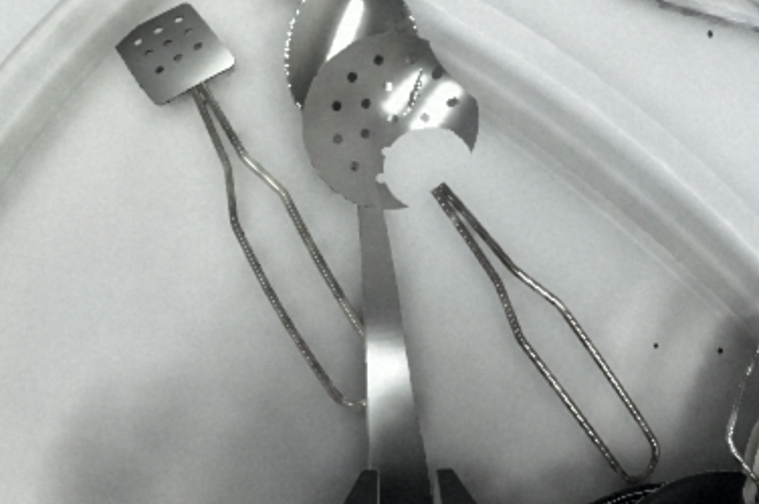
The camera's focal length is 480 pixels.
Along the approach axis, how far is the perforated steel utensil located at (346, 152) ahead of the jaws?
Around 5.1 centimetres forward.

From where the fingers are now, what move reaches the small steel spatula located at (138, 63)? Give all three directions.
The move is 8.8 centimetres left, 10.2 centimetres up and 7.4 centimetres forward.

What left-right shift would put the TCP in line with the perforated steel utensil located at (346, 152)?
About 1.5 centimetres left, I think.

